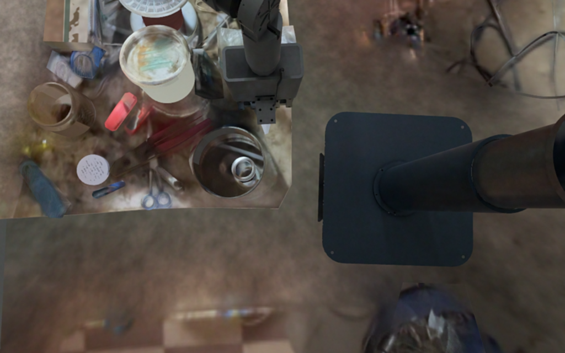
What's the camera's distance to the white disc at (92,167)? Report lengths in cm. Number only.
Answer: 67.0
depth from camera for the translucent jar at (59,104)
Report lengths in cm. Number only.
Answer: 68.1
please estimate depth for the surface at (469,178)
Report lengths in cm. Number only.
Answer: 68.9
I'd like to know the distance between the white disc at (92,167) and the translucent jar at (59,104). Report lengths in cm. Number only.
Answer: 13.9
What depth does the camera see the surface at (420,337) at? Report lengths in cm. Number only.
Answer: 138.4
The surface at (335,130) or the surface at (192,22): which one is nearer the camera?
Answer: surface at (192,22)
